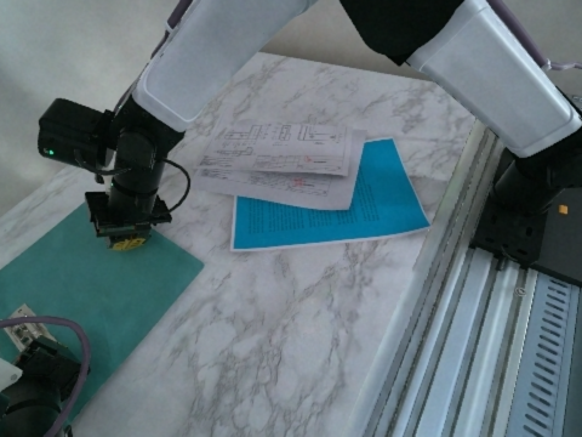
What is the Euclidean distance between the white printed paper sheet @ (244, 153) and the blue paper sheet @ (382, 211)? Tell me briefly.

My estimate is 28.4 cm.

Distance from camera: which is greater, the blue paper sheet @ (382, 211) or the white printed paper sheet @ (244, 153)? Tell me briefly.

Farther: the white printed paper sheet

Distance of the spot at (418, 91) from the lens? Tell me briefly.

Approximately 60.5 cm.

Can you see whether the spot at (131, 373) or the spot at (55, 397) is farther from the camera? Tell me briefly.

That's the spot at (131, 373).

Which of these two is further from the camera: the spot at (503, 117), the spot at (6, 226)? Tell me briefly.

It would be the spot at (6, 226).

